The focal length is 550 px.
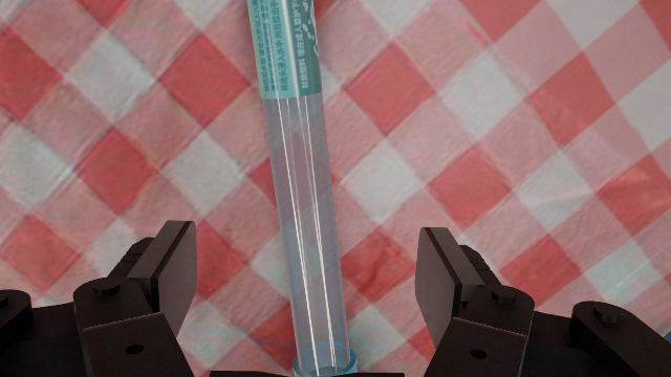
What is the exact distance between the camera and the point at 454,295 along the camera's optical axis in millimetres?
119

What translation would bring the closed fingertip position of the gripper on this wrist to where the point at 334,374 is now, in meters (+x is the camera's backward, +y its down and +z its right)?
(-0.115, 0.071, 0.007)

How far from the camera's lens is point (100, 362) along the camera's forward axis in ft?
0.25

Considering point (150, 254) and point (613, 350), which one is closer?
point (613, 350)

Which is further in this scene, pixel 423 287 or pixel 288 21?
pixel 288 21

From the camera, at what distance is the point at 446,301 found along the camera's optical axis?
0.12 m

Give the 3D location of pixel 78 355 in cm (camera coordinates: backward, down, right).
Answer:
(-10.3, 3.1, -4.8)

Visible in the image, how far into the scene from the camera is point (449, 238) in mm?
143

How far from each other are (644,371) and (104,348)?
8.4 cm

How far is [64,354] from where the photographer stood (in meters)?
0.10

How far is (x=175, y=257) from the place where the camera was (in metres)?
0.13

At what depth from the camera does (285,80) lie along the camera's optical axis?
0.23 meters

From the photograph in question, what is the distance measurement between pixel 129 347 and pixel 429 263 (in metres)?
0.08

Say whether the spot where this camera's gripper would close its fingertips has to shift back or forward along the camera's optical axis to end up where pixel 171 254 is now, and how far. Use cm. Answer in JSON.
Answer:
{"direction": "back", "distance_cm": 2.8}

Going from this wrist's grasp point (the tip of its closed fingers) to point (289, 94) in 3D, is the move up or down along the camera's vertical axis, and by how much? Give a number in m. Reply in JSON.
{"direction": "up", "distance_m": 0.058}

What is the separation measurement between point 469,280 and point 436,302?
0.02 metres

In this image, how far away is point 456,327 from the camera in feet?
0.30

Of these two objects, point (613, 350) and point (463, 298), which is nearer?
point (613, 350)

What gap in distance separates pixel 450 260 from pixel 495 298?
2.1 centimetres

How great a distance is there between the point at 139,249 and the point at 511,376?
9.5cm

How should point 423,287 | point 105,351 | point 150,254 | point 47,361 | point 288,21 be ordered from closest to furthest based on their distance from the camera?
1. point 105,351
2. point 47,361
3. point 150,254
4. point 423,287
5. point 288,21

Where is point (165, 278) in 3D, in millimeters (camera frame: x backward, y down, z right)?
(-120, 20, -37)

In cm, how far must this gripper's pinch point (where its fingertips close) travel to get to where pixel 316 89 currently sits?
9.9

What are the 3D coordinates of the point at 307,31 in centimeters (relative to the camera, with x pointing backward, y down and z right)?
(-22.4, -6.4, -1.1)

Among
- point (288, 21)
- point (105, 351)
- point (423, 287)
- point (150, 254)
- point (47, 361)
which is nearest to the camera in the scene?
point (105, 351)

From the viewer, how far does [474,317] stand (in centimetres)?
10.3
